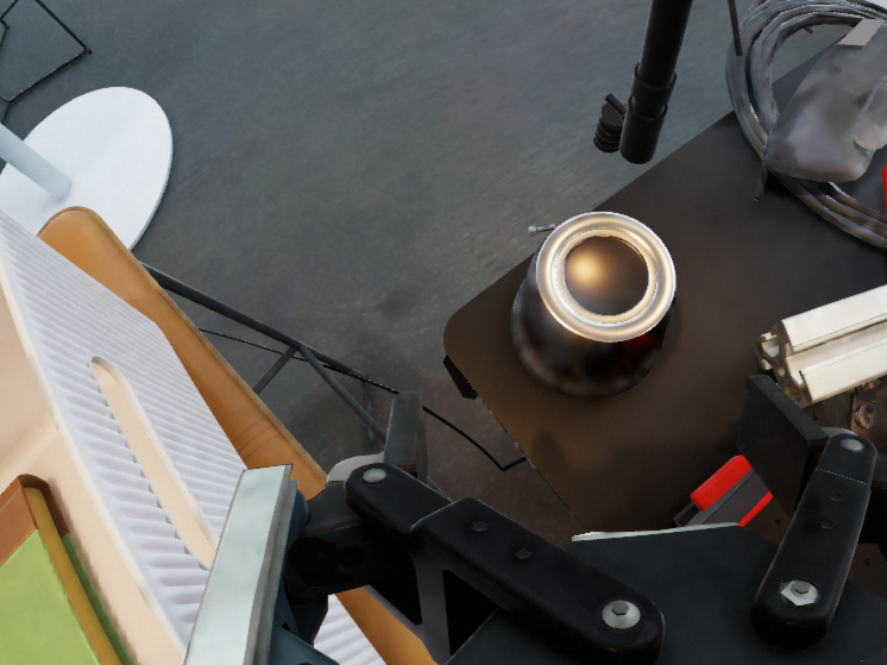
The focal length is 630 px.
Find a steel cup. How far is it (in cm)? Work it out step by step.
Position in the image: (620, 276)
Opposite edges: (523, 281), (665, 329)
Span in pixels = sqrt((665 - 523)**2 + (329 - 281)**2) = 150 px
Physical span ~ 6.1 cm
Distance from the camera = focal length * physical span / span in pixels = 630 * 6.1 / 150 = 25.6 cm
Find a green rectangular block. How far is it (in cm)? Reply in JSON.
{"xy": [23, 588], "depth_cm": 29.2}
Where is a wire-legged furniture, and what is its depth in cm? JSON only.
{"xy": [71, 33], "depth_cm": 120.6}
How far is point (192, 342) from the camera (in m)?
0.363
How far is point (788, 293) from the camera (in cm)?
30.1
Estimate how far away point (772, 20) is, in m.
0.321
